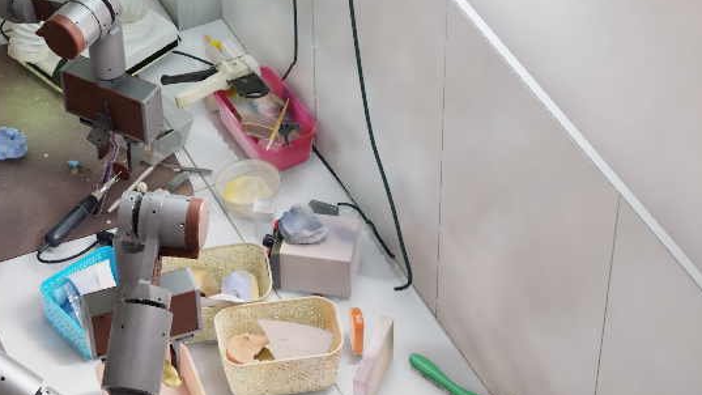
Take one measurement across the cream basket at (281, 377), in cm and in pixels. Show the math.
Actual span ≈ 18.1 cm
Edge pixels: (220, 355), (343, 338)
Span in the image = sqrt((343 - 220)^2 + (355 - 338)^2) = 124 px
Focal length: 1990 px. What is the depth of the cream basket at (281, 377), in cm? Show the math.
Distance from the camera = focal length * actual span / span in the image = 1990 * 18.1 / 124 = 290.5 cm
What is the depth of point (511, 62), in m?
2.370
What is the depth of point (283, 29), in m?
3.115
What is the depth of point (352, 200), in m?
3.071
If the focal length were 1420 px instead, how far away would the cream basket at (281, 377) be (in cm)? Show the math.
Distance from the camera = focal length * actual span / span in the image = 1420 * 18.1 / 124 = 207.3 cm
